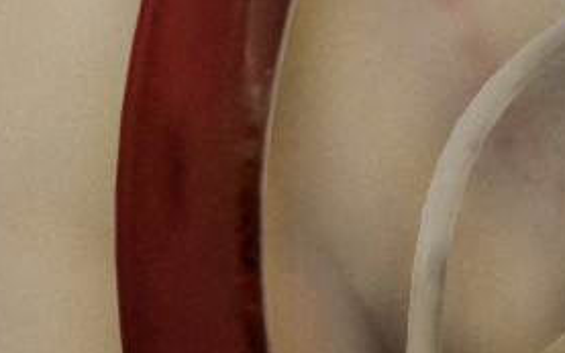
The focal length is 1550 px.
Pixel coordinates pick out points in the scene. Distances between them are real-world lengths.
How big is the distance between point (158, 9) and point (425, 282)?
3.3 cm

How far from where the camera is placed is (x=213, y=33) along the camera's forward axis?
0.13 meters

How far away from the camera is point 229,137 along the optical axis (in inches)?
5.16

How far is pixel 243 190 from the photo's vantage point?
0.13 m

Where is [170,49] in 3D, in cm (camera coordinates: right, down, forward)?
(-1.0, -1.1, 13.2)

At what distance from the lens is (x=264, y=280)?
0.433ft

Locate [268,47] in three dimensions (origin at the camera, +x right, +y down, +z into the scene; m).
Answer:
(-0.001, -0.011, 0.133)

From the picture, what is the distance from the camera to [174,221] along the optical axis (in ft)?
0.42

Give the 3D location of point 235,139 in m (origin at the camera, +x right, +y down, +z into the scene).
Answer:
(-0.004, -0.003, 0.131)

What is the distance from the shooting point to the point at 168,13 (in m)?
0.13

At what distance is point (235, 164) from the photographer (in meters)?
0.13

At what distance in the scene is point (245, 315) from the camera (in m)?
0.13

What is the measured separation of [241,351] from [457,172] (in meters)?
0.03

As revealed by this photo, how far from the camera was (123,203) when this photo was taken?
0.13 metres
